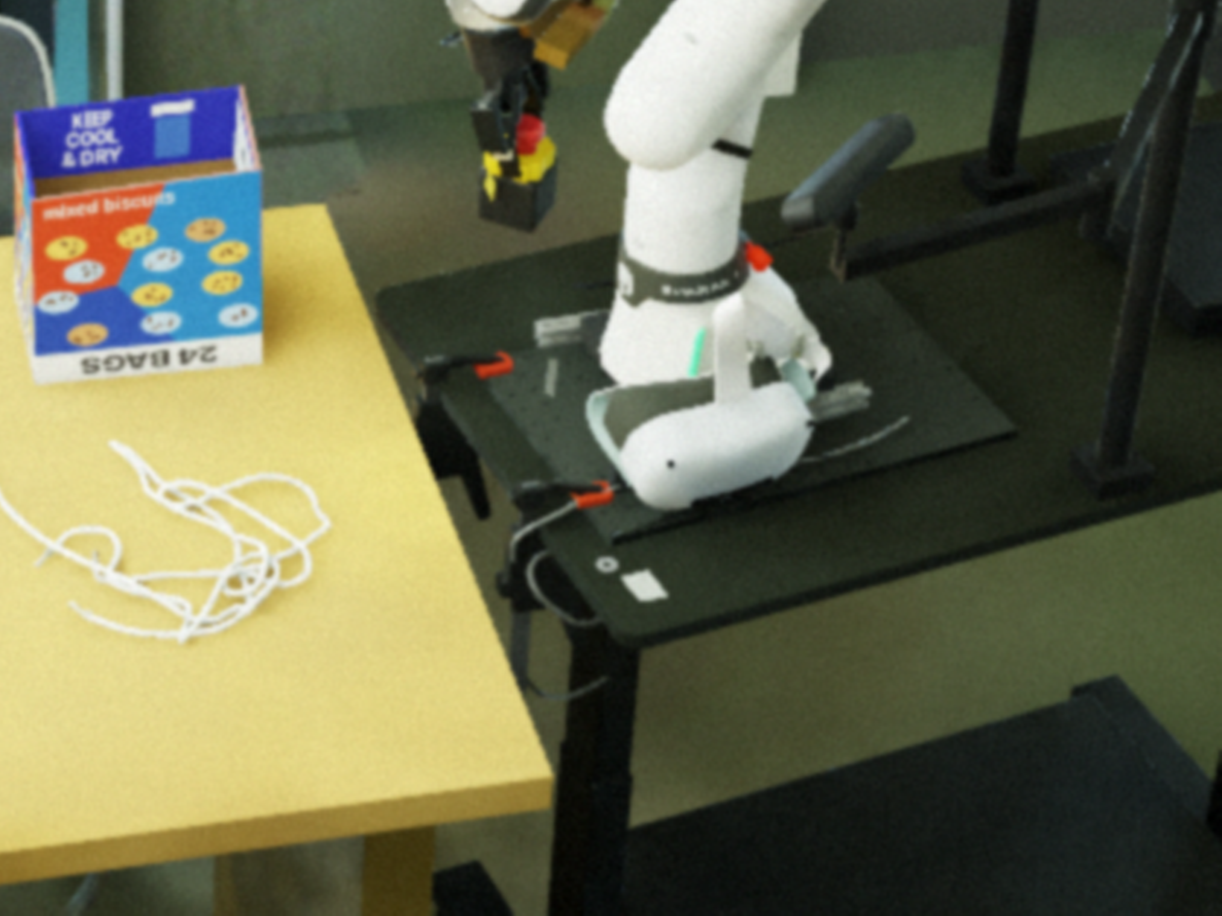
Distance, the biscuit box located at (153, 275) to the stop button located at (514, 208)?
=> 39 centimetres
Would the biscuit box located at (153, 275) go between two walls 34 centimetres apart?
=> yes
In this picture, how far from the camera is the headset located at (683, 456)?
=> 362 centimetres
